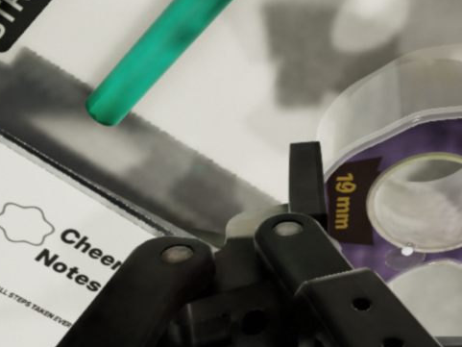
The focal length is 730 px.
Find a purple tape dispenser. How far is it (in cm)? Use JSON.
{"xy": [377, 217], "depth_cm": 16.3}
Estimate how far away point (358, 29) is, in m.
0.193
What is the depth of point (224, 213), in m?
0.233
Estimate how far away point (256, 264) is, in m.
0.125
